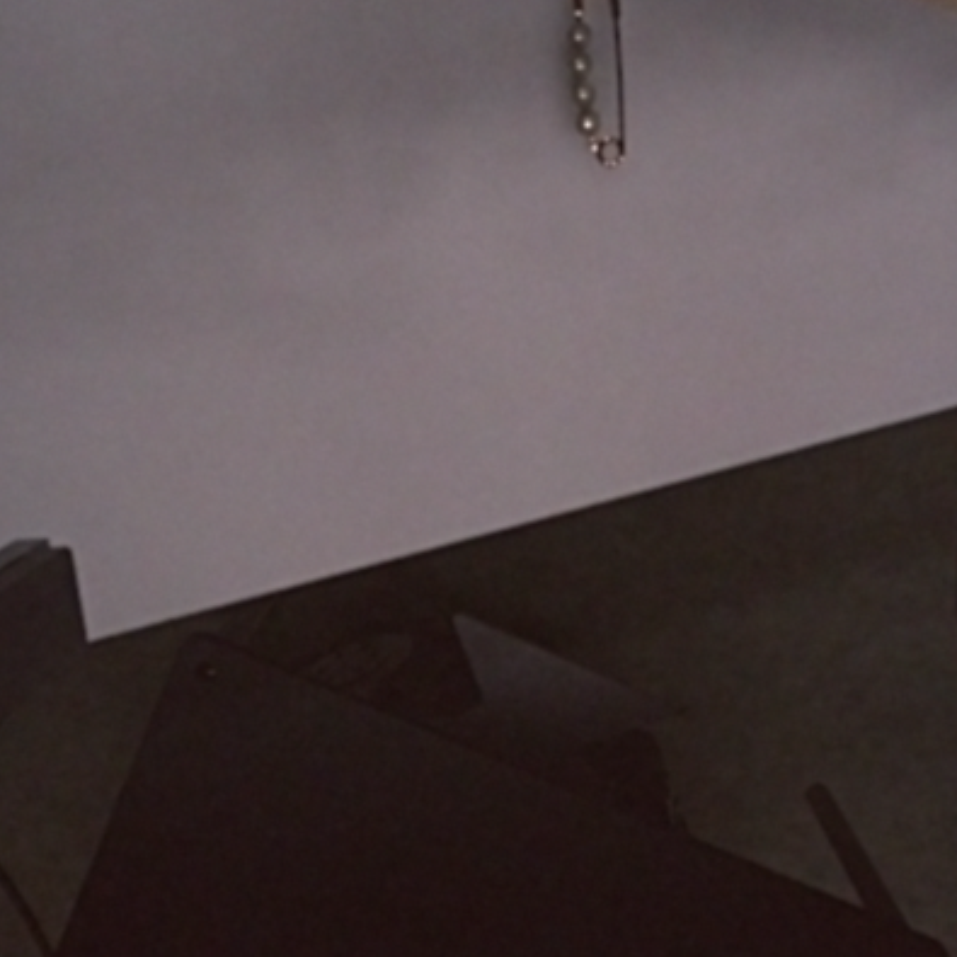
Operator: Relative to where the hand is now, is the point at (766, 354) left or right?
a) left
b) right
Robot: b
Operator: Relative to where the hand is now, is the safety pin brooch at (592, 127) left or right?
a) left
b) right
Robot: b
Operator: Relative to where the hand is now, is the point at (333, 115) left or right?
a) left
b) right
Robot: a
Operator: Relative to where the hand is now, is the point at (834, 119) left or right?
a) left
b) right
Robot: b
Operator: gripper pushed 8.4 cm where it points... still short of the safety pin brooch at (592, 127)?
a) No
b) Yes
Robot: b
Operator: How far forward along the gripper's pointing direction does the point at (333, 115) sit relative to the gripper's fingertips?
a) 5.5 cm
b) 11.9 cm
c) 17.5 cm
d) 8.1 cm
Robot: b
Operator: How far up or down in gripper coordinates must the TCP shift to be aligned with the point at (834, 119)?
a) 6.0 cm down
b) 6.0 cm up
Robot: b
